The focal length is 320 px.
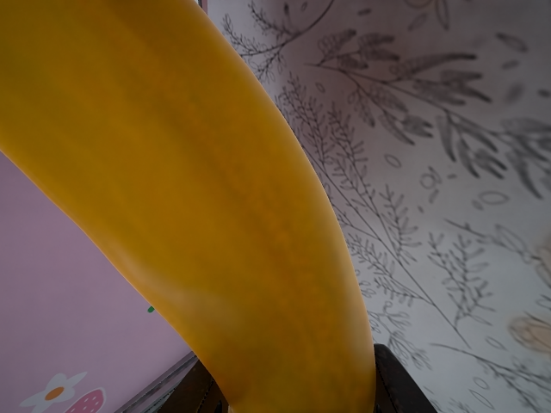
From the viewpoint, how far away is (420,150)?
0.127 meters

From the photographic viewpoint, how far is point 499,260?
0.404 ft

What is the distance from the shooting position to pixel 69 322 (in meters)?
0.327

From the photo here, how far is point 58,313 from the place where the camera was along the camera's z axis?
0.311 meters

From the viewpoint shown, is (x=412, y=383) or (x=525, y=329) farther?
(x=525, y=329)

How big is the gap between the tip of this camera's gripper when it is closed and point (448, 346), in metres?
0.107

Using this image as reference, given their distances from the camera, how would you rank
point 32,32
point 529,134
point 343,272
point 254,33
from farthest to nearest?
point 254,33, point 529,134, point 343,272, point 32,32

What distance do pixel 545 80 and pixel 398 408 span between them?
0.318 ft

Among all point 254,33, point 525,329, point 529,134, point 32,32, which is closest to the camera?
point 32,32

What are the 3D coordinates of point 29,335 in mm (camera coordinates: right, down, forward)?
(-225, 119, 301)

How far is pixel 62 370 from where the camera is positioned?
1.175 feet

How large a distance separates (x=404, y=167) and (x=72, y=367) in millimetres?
415

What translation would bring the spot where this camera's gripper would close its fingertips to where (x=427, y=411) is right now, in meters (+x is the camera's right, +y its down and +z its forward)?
(0.024, -0.002, -0.030)

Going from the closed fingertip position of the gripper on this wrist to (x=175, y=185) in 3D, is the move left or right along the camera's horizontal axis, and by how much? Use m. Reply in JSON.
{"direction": "left", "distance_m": 0.020}

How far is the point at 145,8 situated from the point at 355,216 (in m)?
0.143

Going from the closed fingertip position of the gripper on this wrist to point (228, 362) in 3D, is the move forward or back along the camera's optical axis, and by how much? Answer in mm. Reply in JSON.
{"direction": "back", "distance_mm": 38}

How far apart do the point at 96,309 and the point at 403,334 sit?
30.9cm

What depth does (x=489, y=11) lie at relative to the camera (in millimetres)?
94

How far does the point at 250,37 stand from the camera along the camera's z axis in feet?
0.550

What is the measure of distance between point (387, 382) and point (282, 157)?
0.191 ft

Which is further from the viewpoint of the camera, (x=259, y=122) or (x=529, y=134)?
(x=529, y=134)

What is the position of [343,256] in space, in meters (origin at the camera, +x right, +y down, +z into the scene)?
(0.014, 0.010, 0.064)

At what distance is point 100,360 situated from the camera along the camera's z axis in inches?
15.58

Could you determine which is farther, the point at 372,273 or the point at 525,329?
the point at 372,273

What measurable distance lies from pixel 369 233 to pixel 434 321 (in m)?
0.054

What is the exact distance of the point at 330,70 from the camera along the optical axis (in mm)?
142

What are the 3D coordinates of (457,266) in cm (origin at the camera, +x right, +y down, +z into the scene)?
(7.8, 2.6, 13.8)
